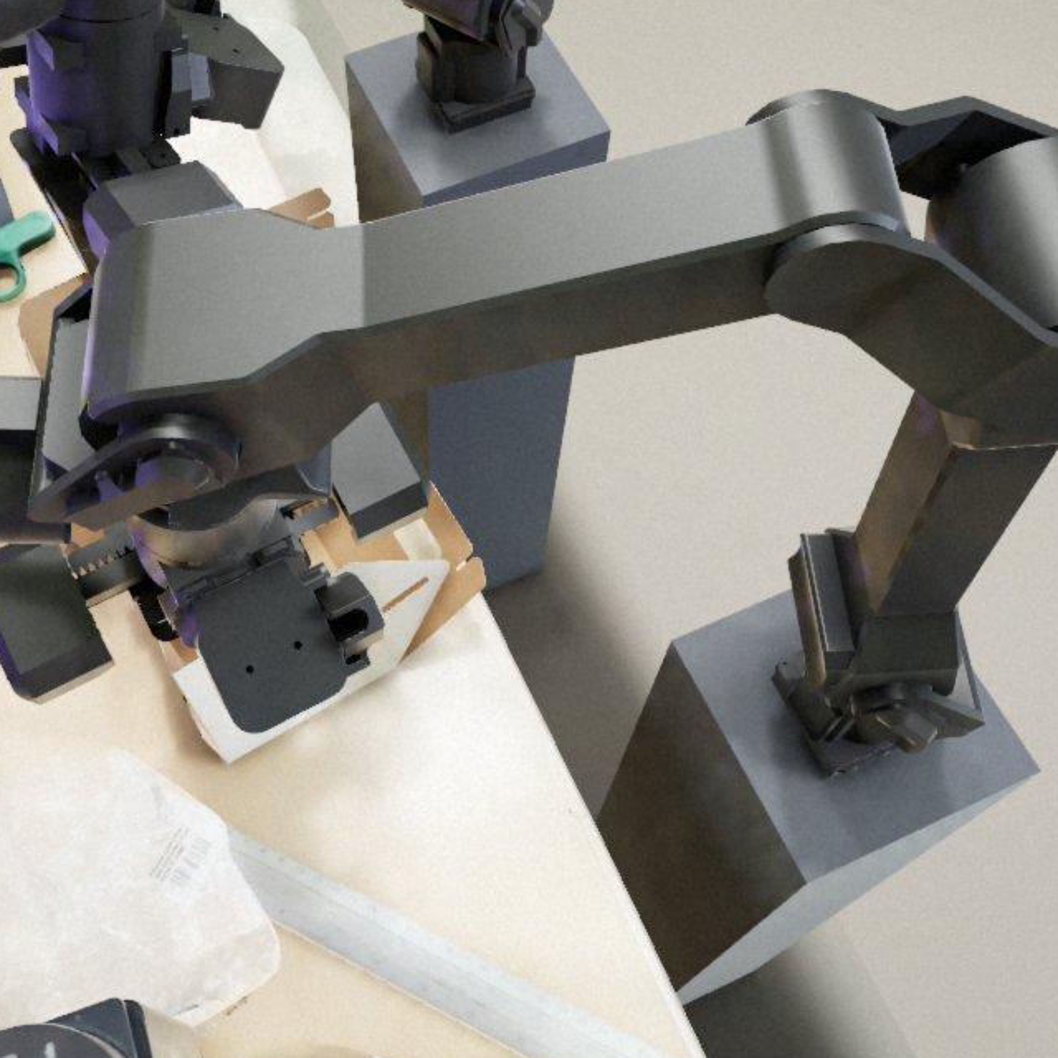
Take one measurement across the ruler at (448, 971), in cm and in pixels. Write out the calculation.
True size ≈ 3.2 cm
Edges: (430, 1006), (462, 945)
Size in pixels = √((462 - 430)² + (1006 - 945)²) = 69 px
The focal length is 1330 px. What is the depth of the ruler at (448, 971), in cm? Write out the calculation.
Depth = focal length · true size / size in pixels = 1330 · 3.2 / 69 = 61.7 cm
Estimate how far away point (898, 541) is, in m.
0.495
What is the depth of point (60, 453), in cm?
40.3
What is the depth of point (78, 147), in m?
0.571
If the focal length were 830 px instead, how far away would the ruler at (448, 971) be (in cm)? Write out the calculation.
Depth = focal length · true size / size in pixels = 830 · 3.2 / 69 = 38.5 cm
